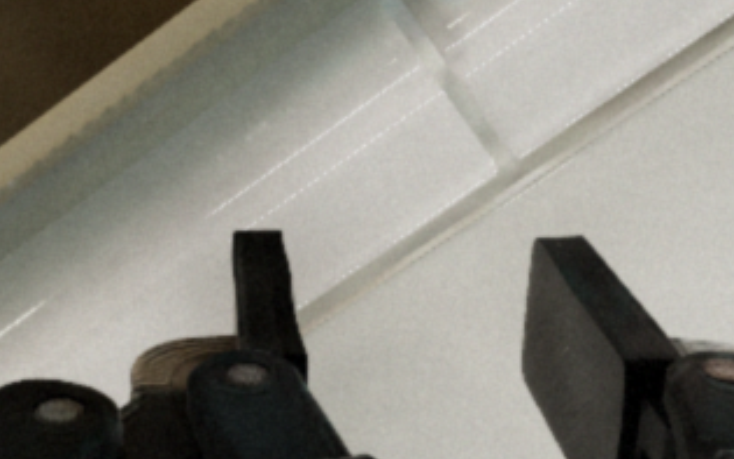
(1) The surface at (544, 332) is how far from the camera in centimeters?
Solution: 16.7 cm.
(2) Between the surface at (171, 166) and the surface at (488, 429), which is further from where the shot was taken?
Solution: The surface at (488, 429).
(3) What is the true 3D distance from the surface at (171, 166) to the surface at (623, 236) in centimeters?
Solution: 7.8 cm.
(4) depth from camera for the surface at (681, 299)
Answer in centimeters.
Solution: 22.5 cm.
